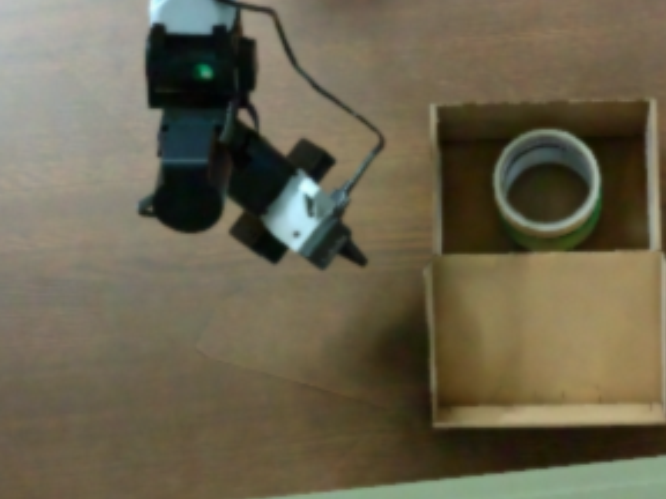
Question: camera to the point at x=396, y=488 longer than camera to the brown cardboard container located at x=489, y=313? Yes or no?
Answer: no

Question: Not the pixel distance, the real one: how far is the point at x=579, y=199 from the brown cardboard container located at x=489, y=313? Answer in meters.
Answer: 0.16 meters

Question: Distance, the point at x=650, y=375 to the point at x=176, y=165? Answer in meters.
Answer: 0.46 meters

